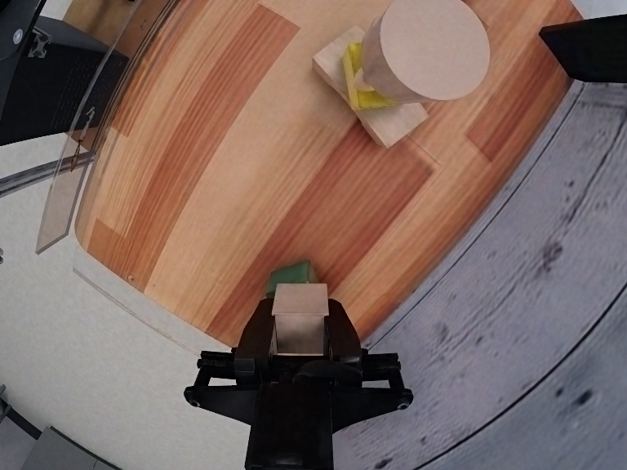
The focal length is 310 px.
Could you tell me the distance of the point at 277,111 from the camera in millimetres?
169

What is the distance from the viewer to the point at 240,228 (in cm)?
19.7

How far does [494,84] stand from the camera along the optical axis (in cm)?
15.9

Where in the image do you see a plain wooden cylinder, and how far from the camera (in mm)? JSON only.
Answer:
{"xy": [438, 65], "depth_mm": 59}

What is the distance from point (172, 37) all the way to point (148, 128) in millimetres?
61

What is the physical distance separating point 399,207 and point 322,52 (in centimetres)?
10.6

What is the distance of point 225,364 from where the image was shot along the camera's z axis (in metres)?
0.130

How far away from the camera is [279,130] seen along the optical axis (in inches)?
6.85

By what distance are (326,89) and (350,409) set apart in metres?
0.166

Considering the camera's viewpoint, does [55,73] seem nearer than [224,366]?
No

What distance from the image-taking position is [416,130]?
0.567 ft

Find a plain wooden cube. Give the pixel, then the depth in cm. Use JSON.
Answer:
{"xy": [305, 331], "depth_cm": 15.6}

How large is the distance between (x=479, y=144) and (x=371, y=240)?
0.098 metres

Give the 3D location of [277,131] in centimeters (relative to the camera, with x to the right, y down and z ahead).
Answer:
(-2.2, -6.1, 17.4)

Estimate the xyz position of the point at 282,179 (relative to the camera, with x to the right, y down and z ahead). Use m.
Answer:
(-0.019, -0.034, 0.185)

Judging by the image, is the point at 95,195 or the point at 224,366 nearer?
the point at 224,366

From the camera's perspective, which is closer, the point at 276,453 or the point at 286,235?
the point at 276,453

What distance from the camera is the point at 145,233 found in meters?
0.199

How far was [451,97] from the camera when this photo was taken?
0.204 ft
